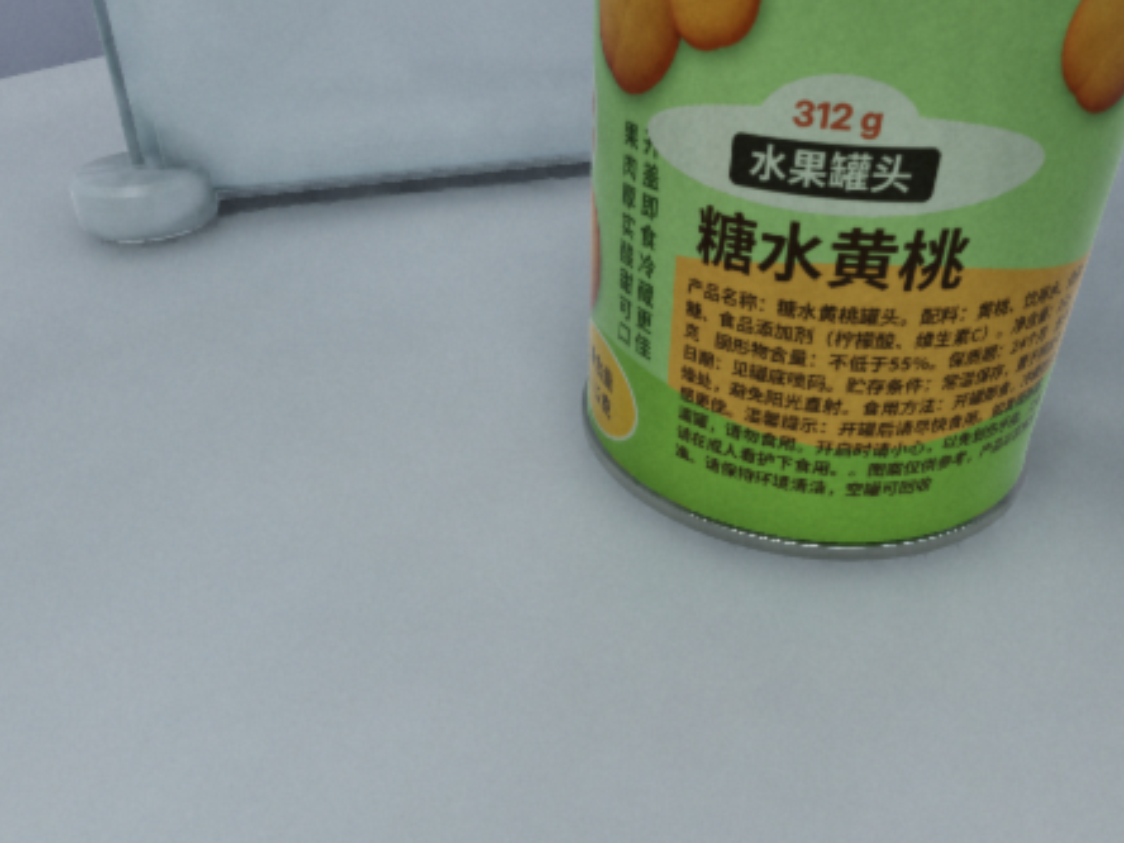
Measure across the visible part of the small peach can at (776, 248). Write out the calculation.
Real span ≈ 6.6 cm
Opposite edges: (589, 244), (1088, 256)
Apparent span = √((1088 − 589)² + (256 − 244)²) = 499 px
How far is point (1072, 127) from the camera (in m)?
0.10
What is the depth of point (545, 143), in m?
0.26
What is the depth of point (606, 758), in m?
0.11
